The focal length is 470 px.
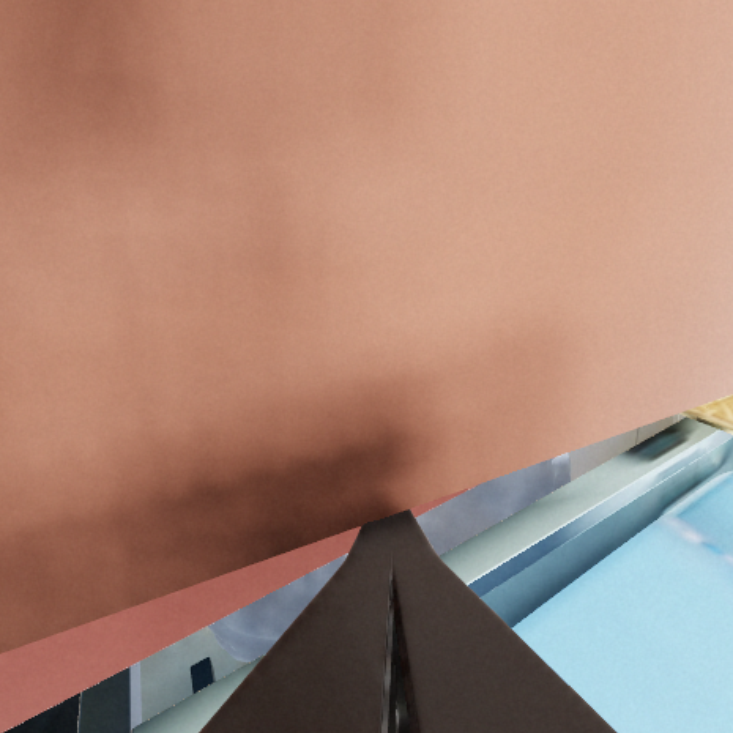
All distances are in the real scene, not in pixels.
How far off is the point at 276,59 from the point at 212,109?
0.010 m

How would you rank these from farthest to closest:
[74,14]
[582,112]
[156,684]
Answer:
[156,684]
[582,112]
[74,14]

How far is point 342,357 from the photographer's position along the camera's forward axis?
0.249 feet

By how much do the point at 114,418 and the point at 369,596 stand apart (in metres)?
0.042

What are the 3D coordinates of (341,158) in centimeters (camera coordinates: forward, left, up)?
(6.2, 0.3, 3.0)

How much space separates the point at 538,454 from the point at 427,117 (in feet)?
0.242

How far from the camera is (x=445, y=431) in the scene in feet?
0.297

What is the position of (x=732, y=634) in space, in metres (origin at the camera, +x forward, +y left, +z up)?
(0.306, -0.232, -0.164)

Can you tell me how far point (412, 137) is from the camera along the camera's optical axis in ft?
0.212

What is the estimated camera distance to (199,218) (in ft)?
0.196

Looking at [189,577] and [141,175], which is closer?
[141,175]

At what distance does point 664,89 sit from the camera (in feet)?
0.251

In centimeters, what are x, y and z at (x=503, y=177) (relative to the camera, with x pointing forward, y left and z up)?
(7.3, -2.3, 3.2)

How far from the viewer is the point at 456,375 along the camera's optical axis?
8.6cm

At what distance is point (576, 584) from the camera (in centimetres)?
36.6

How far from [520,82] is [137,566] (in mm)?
95

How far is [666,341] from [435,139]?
76 millimetres

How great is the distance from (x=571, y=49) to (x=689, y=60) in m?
0.028

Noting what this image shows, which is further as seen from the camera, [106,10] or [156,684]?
[156,684]

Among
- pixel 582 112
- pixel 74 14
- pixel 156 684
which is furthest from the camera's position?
pixel 156 684

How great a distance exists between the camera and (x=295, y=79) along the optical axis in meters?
0.056

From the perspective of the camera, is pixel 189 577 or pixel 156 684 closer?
pixel 189 577

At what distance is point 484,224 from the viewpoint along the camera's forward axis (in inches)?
2.95
